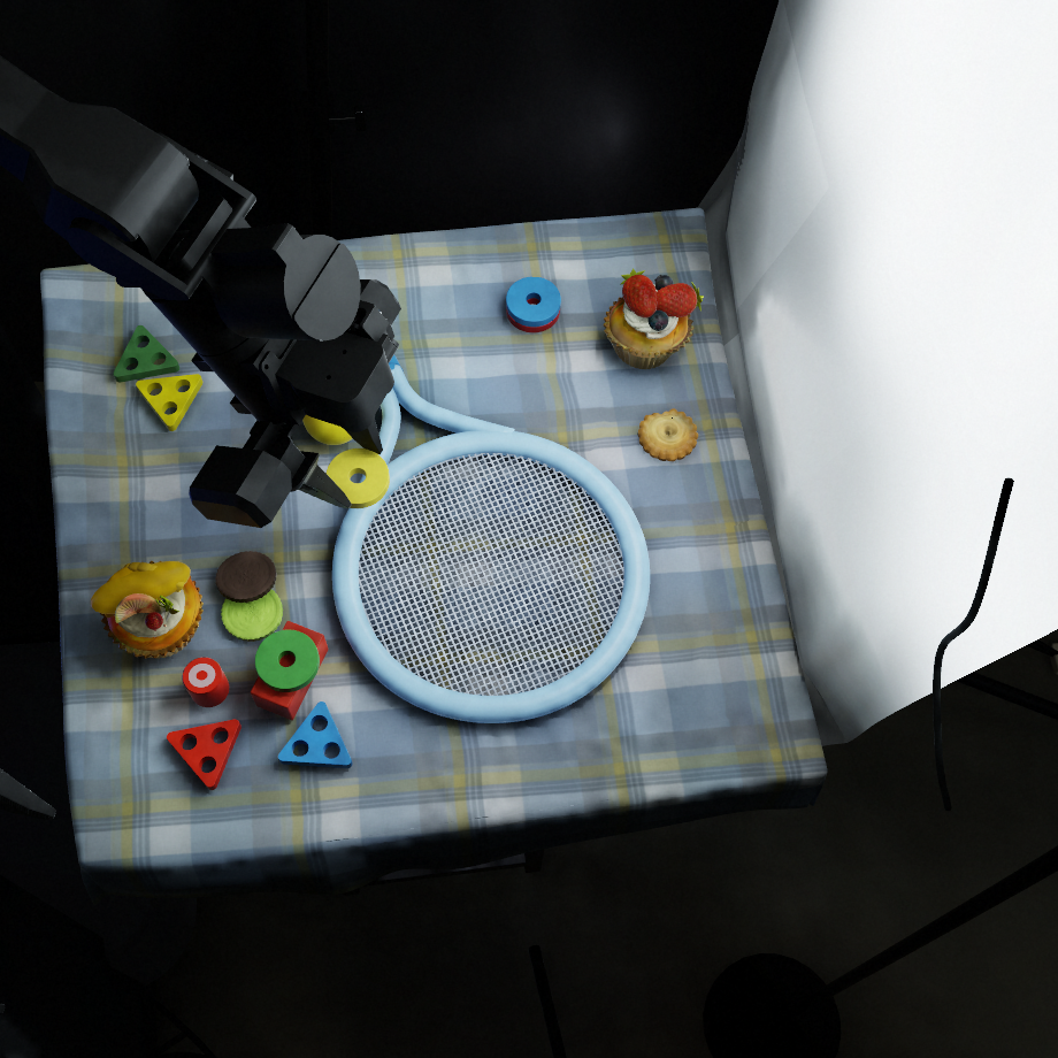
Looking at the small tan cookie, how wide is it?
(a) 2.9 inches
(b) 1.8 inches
(b)
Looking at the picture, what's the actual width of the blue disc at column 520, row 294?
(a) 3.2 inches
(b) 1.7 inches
(b)
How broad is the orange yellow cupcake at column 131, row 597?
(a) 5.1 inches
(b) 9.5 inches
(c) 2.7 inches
(c)
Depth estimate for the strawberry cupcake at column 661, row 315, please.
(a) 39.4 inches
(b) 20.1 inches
(a)
